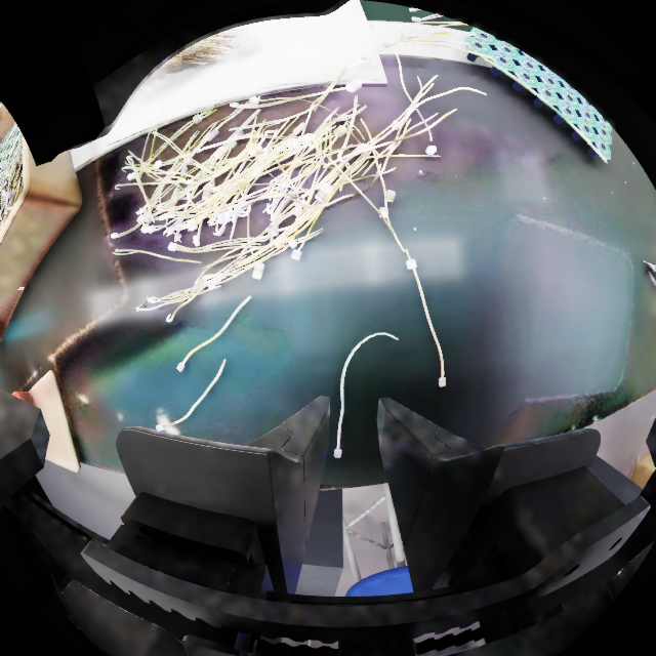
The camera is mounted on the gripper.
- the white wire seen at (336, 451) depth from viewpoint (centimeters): 14.3
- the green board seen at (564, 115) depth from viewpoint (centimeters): 9.7
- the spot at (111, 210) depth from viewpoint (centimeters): 13.4
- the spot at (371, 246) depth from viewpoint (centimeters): 13.3
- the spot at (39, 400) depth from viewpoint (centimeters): 15.2
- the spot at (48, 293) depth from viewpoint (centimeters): 14.3
